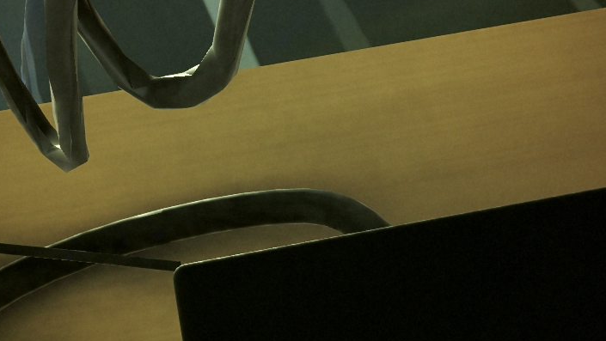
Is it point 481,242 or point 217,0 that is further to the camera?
point 217,0

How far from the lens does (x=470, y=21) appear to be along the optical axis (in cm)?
132.5

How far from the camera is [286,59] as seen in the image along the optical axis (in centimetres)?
135.4

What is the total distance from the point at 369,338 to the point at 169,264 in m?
0.118

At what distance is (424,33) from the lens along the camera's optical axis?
4.361 ft

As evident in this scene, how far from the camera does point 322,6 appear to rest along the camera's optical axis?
1.392 metres

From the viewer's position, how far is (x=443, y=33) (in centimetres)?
132.3

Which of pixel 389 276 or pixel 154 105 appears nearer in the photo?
pixel 154 105

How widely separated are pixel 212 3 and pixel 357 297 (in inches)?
44.51

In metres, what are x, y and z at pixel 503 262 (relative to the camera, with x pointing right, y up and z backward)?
(0.055, -0.025, -0.345)

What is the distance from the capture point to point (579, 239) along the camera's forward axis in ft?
1.146

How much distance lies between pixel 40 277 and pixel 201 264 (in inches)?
4.76

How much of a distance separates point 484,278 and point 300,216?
119 millimetres

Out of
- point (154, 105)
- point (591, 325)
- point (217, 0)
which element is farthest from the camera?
point (217, 0)

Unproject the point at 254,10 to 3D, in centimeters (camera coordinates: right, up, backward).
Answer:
(-5.6, 18.1, -141.6)

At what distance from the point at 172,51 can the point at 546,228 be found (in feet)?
3.537

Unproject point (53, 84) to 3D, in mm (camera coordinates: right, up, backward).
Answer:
(-34, 12, -172)

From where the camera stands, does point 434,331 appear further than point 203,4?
No

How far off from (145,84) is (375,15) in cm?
119.1

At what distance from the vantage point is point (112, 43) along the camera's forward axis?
0.632 feet

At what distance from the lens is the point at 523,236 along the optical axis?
13.81 inches

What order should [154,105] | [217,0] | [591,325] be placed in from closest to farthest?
[154,105] < [591,325] < [217,0]

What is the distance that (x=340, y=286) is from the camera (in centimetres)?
34.2
